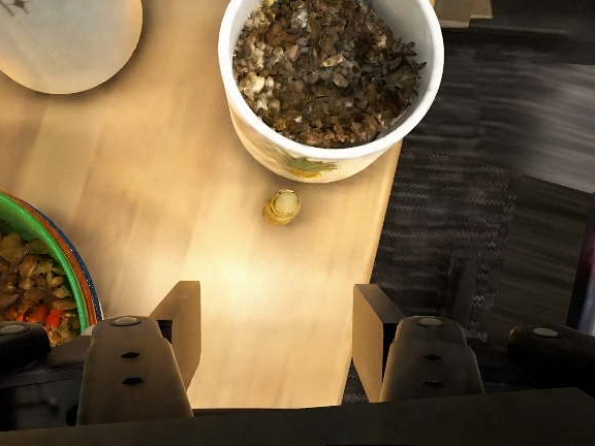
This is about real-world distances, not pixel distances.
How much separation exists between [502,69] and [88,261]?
4.268 feet

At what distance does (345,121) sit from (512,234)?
3.831 feet

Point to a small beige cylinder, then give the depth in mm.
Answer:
[275,204], 220 mm

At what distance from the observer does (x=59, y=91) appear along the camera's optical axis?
23.5 cm

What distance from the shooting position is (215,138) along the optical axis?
250 mm

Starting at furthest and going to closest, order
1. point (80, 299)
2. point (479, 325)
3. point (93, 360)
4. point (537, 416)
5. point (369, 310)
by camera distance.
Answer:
point (479, 325) → point (80, 299) → point (369, 310) → point (93, 360) → point (537, 416)

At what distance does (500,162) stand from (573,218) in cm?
20.5

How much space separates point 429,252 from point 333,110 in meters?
1.09

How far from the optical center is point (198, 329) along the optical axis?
0.14 metres

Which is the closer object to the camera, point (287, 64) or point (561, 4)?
point (287, 64)

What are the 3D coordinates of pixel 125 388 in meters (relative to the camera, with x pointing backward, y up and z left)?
(-0.062, -0.019, 0.019)

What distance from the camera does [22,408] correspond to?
0.09 m

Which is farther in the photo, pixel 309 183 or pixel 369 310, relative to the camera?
pixel 309 183

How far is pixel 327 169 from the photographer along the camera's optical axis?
21.4cm

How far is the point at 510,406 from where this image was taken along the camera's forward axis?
0.061ft

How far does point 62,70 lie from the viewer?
0.22 meters

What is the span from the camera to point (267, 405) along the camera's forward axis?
0.771ft

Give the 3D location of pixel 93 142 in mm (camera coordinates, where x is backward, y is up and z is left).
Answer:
(-246, 36, 91)
